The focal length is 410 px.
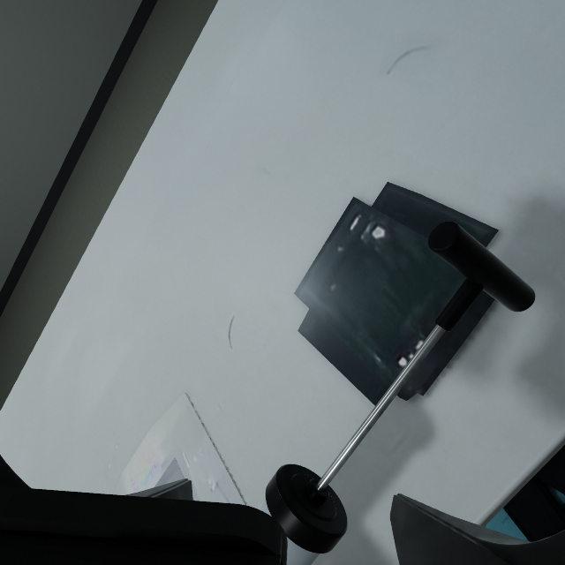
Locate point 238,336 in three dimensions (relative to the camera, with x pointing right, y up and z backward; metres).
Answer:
(-0.045, -0.056, -0.422)

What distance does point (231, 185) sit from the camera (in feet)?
1.632

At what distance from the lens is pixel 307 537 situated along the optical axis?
185 millimetres

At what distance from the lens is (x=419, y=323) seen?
11.57 inches

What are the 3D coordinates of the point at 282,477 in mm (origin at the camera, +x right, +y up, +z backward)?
(0, -97, -205)

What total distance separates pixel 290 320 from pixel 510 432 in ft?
0.639

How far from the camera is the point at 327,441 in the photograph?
0.323 m

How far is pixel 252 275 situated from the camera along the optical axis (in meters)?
0.431

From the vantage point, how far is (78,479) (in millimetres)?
567

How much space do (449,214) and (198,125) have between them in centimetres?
41.9

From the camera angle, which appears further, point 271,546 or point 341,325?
point 341,325

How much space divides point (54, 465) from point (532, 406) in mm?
661

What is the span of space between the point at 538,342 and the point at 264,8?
1.762 feet

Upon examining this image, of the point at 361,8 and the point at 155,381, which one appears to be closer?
the point at 361,8

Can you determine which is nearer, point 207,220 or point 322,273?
point 322,273

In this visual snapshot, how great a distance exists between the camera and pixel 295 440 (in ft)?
1.127

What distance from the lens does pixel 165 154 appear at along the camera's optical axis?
0.637 m
